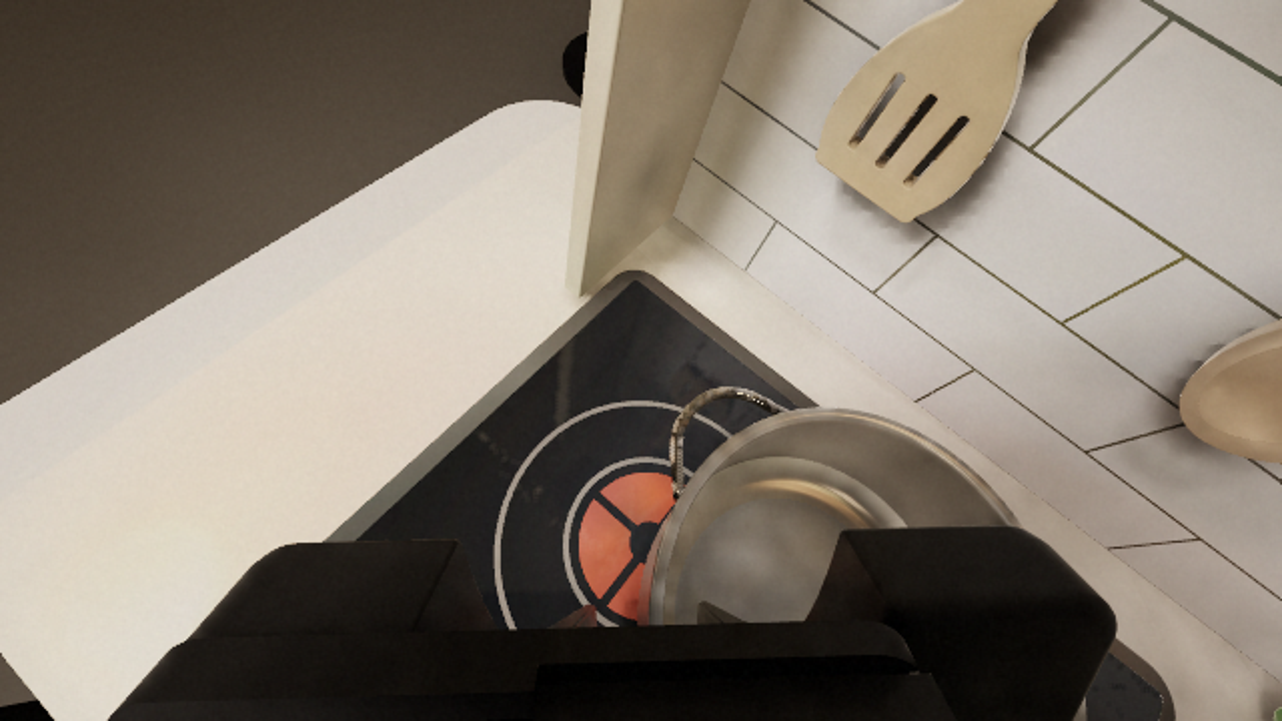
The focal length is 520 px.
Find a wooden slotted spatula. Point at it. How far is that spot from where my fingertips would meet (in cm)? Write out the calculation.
Where the fingertips would meet: at (647, 615), depth ≈ 15.2 cm
Wooden slotted spatula: at (944, 51), depth ≈ 12.4 cm
Forward = object depth − fingertip depth = 12.4 − 15.2 = -2.8 cm
Right of the fingertips ≈ 7.1 cm
Down from the fingertips ≈ -14.9 cm
Distance = √(forward² + right² + down²) = √((-2.8)² + 7.1² + (-14.9)²) = 16.7 cm
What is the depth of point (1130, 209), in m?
0.140
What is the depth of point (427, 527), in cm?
17.4
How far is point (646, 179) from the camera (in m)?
0.196
